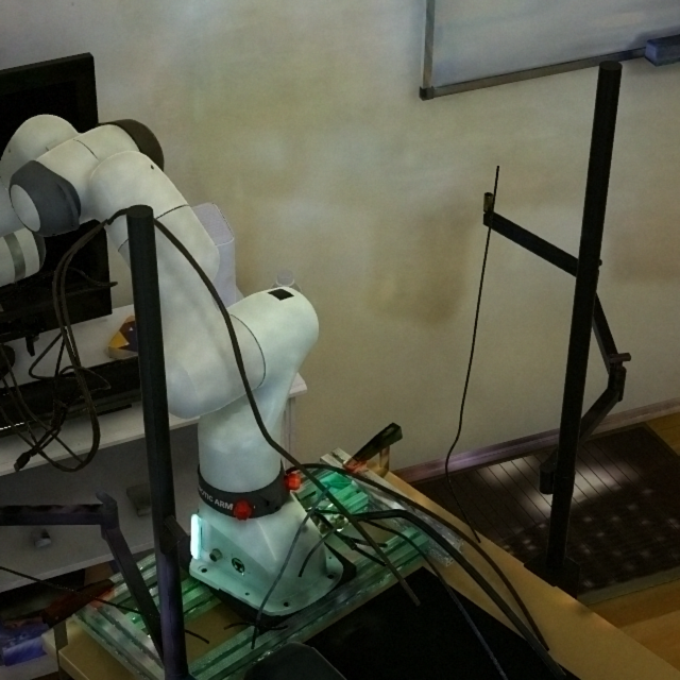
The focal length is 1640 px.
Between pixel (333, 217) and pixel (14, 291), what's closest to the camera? Pixel (14, 291) is the nearer one.
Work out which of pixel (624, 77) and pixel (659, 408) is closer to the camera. Should be pixel (624, 77).
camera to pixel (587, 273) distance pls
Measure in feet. Roughly 6.8 ft.
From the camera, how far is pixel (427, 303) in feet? Depth: 11.3 ft.
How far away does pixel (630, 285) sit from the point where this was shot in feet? That's 12.0 ft.
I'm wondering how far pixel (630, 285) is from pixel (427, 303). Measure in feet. Estimated: 1.7 ft.
